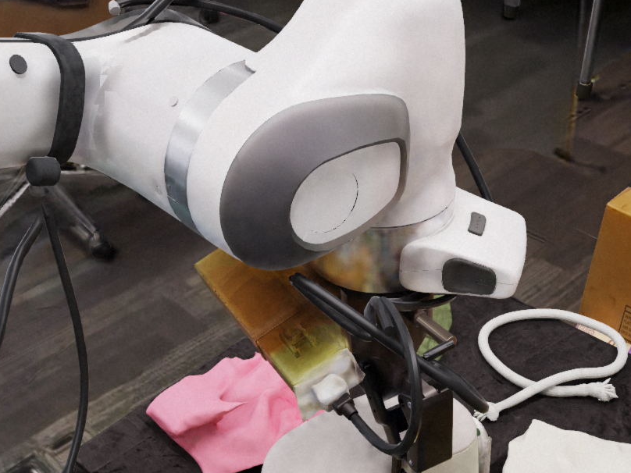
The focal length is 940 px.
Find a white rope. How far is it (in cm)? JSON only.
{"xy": [532, 387], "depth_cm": 113.4}
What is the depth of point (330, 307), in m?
0.464
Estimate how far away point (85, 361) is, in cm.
49.7
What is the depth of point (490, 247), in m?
0.537
